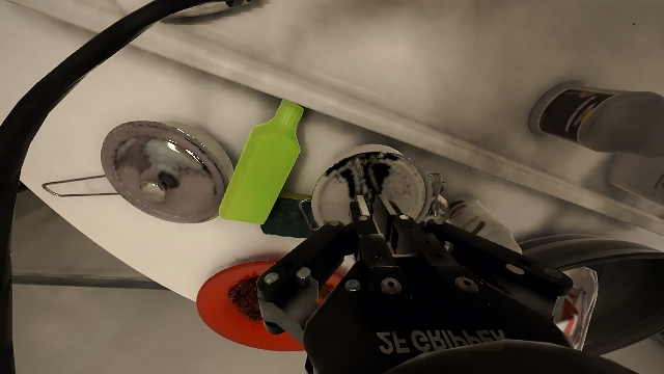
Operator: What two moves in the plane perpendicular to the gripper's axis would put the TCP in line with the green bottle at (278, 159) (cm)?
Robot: left by 8 cm, up by 4 cm
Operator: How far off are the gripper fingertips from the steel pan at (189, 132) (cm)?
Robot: ~16 cm
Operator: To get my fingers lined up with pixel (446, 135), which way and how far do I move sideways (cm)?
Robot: right by 7 cm
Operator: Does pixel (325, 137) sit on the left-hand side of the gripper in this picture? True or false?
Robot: true
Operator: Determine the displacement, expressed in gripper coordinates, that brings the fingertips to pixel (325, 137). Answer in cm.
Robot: left by 4 cm, up by 5 cm, forward by 4 cm
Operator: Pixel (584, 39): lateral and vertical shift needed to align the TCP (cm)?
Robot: right by 15 cm, up by 12 cm
